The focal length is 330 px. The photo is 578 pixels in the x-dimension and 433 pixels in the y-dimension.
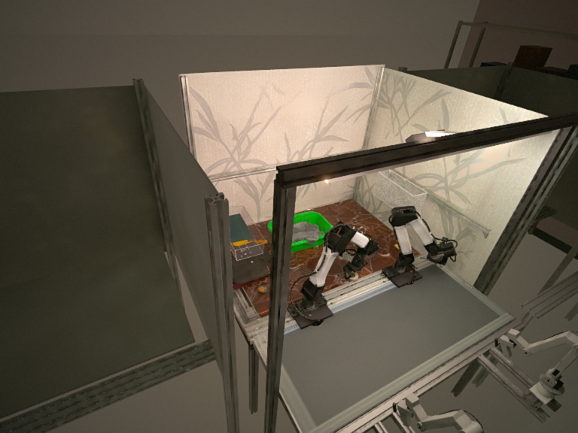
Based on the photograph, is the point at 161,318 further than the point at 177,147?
Yes

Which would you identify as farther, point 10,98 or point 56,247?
point 56,247

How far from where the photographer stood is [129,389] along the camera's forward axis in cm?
125.1

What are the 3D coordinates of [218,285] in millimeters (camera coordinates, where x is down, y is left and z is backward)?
(165, 169, -781)

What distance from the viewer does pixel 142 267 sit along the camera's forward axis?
1.767m

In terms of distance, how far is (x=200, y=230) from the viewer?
102.8 cm

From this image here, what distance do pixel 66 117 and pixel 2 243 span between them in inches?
27.00

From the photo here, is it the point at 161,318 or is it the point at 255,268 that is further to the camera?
the point at 255,268

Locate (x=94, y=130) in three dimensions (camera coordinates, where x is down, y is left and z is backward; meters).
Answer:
(-0.384, 0.868, -1.452)

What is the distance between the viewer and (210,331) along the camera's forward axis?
4.500 feet

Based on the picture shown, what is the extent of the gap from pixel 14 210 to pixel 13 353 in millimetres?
614

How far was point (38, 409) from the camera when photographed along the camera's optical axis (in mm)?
1167

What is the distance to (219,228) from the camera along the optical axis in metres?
0.706

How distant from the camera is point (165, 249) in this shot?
197.3cm

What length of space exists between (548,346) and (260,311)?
1.161 meters

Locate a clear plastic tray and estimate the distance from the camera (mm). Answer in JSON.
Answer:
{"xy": [246, 245], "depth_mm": 1451}

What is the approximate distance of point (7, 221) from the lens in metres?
1.477

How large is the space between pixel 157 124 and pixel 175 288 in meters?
0.818
